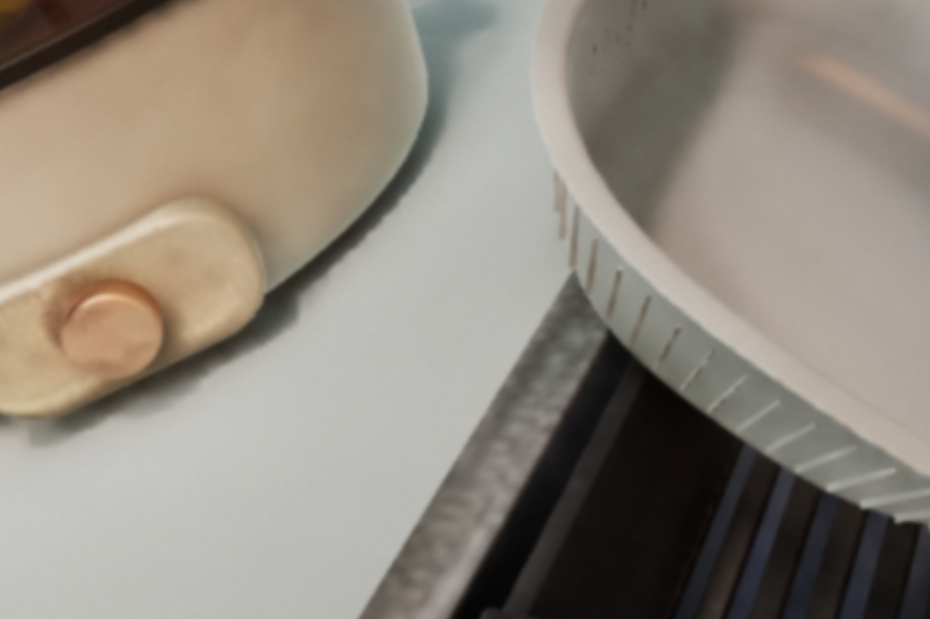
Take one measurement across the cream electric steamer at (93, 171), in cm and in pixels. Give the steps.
Real span ≈ 13.7 cm
Edges: (29, 44), (186, 357)
Apparent span = sqrt((186 - 29)^2 + (357 - 44)^2) = 350 px
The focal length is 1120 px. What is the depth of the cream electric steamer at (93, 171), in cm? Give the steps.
Depth = focal length * real span / apparent span = 1120 * 13.7 / 350 = 43.8 cm
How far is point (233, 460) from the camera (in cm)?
40.3
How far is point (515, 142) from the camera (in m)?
0.52
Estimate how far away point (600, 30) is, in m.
0.37
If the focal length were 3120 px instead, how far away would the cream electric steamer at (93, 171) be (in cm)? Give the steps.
Depth = focal length * real span / apparent span = 3120 * 13.7 / 350 = 122.1 cm
